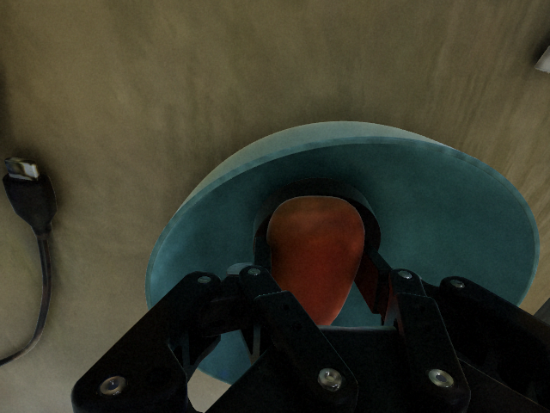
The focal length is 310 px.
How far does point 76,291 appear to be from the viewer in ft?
0.75

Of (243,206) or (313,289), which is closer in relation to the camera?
(313,289)

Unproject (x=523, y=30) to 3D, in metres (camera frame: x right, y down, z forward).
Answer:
(0.112, -0.079, 0.139)

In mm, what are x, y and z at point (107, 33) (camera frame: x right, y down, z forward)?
(-72, -75, 134)

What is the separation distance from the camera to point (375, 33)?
138 millimetres

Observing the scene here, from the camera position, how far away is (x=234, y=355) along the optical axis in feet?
0.61

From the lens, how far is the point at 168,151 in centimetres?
16.7

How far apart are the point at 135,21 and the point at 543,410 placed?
185 mm

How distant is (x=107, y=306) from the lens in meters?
0.24

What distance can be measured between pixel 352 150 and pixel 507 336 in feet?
0.33

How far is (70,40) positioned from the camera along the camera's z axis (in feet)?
0.44

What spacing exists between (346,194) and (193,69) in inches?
3.82

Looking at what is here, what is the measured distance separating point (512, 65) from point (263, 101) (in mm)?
121

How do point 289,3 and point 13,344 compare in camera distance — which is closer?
point 289,3

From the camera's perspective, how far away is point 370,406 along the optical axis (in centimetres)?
6.9

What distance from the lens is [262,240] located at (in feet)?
0.51
